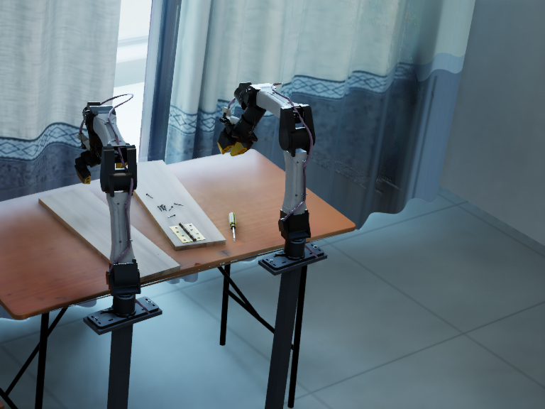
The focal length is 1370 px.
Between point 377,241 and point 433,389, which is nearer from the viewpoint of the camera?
point 433,389

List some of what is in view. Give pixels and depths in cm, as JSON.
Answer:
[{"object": "wooden board", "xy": [147, 176], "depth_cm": 452.2}, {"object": "brass door hinge", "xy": [189, 235], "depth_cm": 419.7}]

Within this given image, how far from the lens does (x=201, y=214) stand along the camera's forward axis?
4340 millimetres

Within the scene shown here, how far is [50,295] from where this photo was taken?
3874mm

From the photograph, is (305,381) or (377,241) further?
(377,241)

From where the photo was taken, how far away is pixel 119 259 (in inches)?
146.81

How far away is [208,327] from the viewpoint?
5183 mm

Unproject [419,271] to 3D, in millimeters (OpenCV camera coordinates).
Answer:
(617, 282, 5770)

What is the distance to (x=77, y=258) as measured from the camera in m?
4.06

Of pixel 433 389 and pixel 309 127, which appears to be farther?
pixel 433 389

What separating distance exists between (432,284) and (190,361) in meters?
1.22

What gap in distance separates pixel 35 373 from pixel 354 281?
1.46 metres

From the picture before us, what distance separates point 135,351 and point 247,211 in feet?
2.82

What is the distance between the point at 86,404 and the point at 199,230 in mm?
834

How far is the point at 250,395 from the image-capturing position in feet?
15.84

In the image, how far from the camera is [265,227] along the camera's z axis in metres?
4.35

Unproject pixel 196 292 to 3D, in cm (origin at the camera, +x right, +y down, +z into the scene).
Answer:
(-29.8, 34.8, 539.7)

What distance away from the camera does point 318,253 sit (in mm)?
4198
